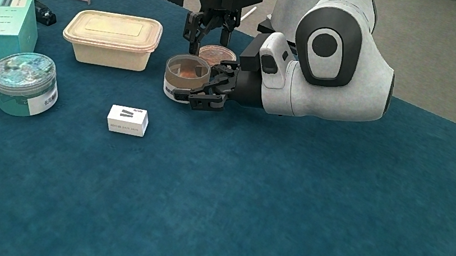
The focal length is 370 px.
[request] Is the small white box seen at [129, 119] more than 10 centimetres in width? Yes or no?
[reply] no
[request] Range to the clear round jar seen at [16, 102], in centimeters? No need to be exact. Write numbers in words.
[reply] fifty-nine centimetres
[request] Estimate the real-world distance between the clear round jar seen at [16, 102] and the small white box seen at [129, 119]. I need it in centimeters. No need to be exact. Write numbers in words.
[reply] eighteen centimetres
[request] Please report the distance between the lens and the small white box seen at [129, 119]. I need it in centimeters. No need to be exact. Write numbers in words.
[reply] fifty-nine centimetres
